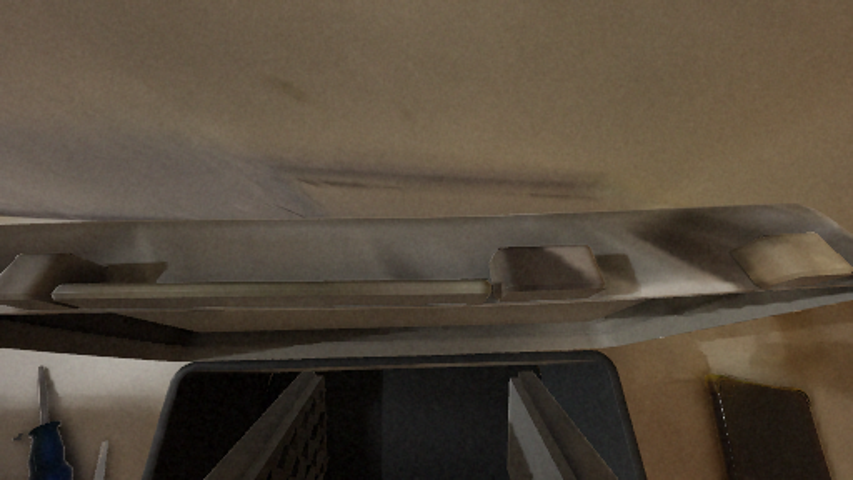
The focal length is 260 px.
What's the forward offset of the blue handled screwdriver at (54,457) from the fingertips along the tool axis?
The blue handled screwdriver at (54,457): 159 mm.

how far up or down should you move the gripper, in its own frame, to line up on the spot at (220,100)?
Move 122 mm up.

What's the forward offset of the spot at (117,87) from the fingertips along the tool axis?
The spot at (117,87): 99 mm.

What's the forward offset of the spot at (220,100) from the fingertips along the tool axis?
The spot at (220,100): 104 mm.

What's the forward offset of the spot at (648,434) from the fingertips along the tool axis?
The spot at (648,434): 180 mm.

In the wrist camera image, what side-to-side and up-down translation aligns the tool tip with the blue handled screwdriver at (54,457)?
Approximately 338 mm left and 167 mm down.

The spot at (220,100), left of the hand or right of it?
It's left for the spot at (220,100).

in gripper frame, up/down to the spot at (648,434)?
163 mm down.

